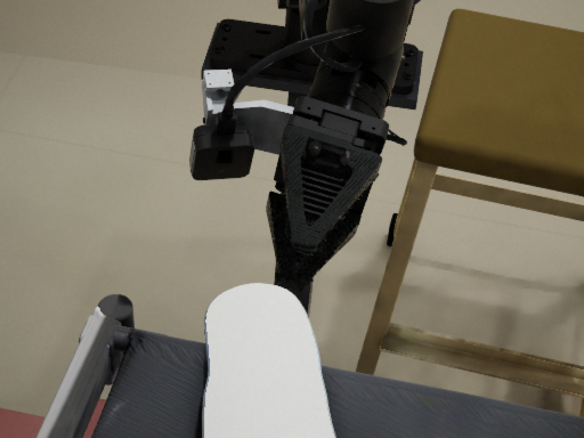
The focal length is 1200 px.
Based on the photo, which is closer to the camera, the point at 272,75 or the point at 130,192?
the point at 272,75

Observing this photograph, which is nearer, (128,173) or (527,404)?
(527,404)

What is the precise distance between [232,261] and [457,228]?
353 millimetres

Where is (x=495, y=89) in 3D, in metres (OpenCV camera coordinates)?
(0.231, -0.147, 1.366)

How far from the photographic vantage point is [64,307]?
66.41 inches

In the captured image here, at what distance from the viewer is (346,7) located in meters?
0.810

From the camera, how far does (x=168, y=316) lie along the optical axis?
5.529ft

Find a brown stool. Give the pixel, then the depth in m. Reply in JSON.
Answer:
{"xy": [521, 129], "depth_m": 1.318}

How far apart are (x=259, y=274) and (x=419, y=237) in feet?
0.839

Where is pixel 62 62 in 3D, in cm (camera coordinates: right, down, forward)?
(-39.8, -27.2, 208.6)

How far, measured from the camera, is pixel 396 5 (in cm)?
80.0

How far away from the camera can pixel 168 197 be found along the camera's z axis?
185.7 cm

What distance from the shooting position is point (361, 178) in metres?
0.786

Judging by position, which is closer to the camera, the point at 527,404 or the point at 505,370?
the point at 505,370

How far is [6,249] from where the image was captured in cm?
176.1

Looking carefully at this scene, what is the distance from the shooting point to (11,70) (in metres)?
2.062

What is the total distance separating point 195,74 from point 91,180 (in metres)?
0.315

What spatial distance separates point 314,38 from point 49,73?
134.3 cm
